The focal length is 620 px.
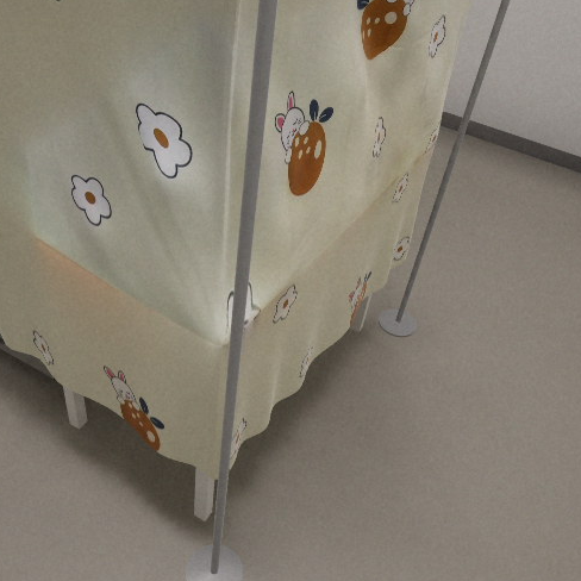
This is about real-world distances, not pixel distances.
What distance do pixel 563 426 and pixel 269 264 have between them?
1.355 metres

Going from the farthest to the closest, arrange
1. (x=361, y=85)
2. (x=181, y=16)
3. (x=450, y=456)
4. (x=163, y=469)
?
(x=450, y=456) → (x=163, y=469) → (x=361, y=85) → (x=181, y=16)

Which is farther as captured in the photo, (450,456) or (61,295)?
(450,456)

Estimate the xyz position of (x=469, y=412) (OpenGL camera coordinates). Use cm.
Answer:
(57.6, -39.3, -200.3)

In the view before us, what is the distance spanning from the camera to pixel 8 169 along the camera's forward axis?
117.9cm

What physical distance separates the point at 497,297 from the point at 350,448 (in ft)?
3.247

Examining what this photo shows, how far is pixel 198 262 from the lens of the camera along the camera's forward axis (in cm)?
104.3

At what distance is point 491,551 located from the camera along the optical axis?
1.654 metres

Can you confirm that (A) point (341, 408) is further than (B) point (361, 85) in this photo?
Yes

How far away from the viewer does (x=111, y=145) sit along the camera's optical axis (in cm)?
100.7

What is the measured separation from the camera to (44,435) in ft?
5.738

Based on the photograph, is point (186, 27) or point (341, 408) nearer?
point (186, 27)

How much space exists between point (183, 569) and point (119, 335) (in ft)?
2.154

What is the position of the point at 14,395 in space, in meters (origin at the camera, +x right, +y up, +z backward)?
(-0.815, -0.312, -1.835)

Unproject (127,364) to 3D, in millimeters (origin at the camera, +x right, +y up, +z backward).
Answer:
(-339, -155, -1295)

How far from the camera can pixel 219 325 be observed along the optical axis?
1.078 metres

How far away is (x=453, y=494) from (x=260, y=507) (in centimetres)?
55.4

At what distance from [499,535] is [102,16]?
157.0 centimetres

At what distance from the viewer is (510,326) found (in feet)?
7.670

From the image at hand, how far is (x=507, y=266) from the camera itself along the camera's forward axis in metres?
2.623

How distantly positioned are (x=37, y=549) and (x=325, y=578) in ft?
2.333

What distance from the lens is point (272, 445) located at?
71.50 inches

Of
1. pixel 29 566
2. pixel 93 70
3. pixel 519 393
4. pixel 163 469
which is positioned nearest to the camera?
pixel 93 70
